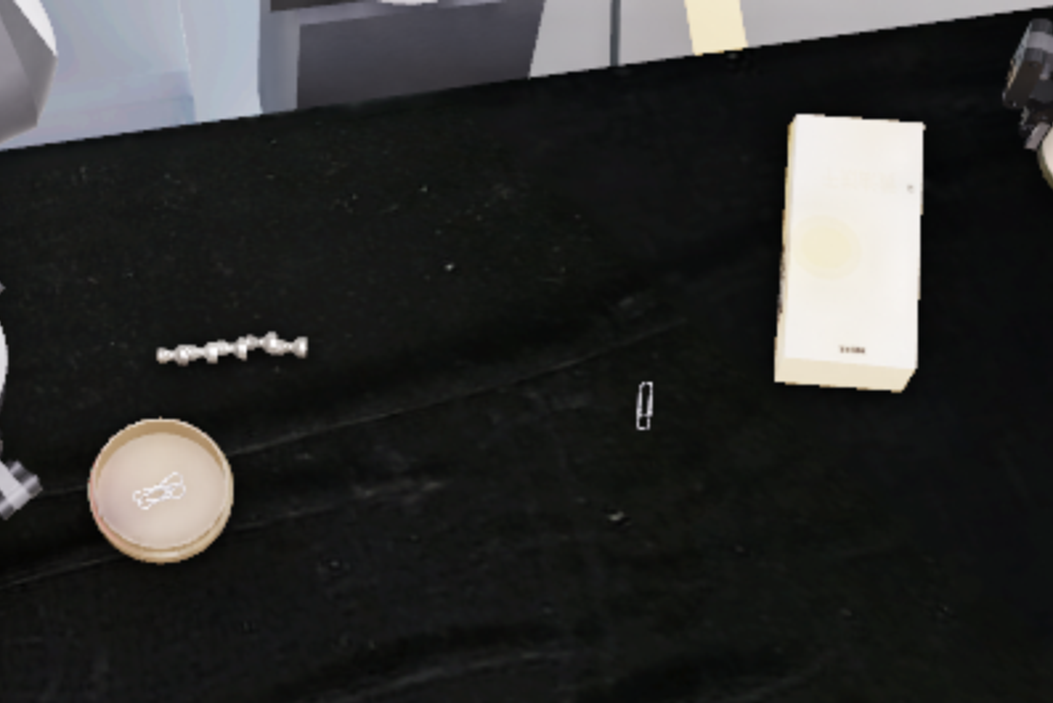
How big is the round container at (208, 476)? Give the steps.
Real size ≈ 7.7 cm
Edges: (110, 440), (212, 542)
Size in the image = √((212 − 110)² + (542 − 440)²) = 144 px
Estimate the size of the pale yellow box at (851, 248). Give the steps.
Real size ≈ 15.3 cm
Edges: (843, 386), (860, 119)
Size in the image = √((860 − 843)² + (386 − 119)²) = 268 px
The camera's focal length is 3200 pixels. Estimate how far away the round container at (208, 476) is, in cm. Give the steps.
Distance = focal length × real size / size in the image = 3200 × 7.7 / 144 = 171.1 cm
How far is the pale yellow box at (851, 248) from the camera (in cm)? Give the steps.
Distance = focal length × real size / size in the image = 3200 × 15.3 / 268 = 182.7 cm
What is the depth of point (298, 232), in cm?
175.3
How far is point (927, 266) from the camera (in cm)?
177.8
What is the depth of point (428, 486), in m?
1.723
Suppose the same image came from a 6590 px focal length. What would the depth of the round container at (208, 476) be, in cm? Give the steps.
Distance = focal length × real size / size in the image = 6590 × 7.7 / 144 = 352.4 cm
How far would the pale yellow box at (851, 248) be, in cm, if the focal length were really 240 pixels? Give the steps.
Distance = focal length × real size / size in the image = 240 × 15.3 / 268 = 13.7 cm
